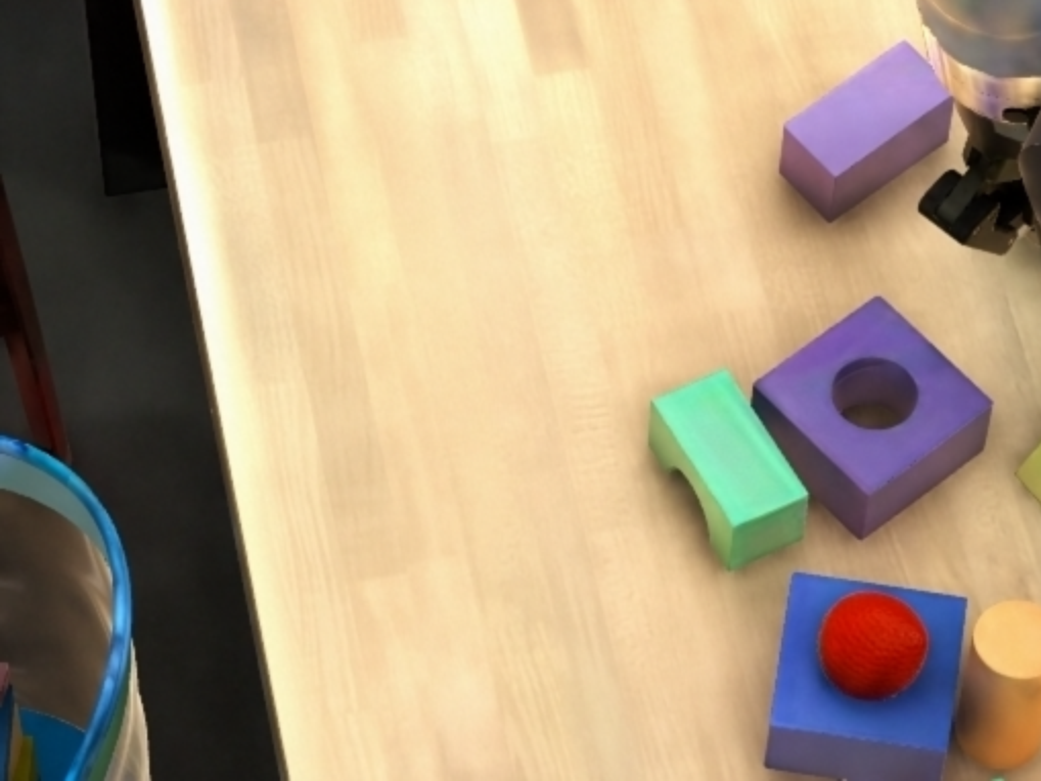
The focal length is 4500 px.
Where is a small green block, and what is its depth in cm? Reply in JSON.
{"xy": [759, 518], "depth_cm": 192.4}
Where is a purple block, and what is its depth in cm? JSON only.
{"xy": [939, 416], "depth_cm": 195.6}
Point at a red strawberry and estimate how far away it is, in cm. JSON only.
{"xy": [855, 663], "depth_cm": 185.8}
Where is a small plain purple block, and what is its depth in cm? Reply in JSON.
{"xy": [896, 95], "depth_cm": 205.3}
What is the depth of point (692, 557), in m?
1.955
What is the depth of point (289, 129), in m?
2.076
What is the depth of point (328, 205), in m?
2.052
